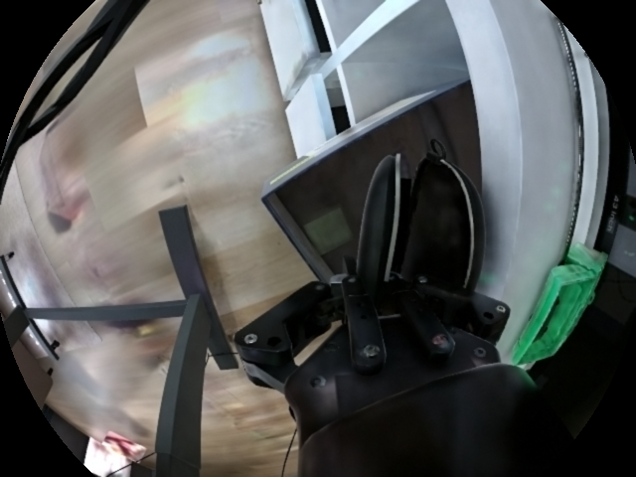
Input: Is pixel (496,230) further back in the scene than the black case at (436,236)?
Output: nope
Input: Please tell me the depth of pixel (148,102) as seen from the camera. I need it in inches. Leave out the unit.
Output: 17.4
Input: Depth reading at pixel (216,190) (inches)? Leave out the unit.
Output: 23.7
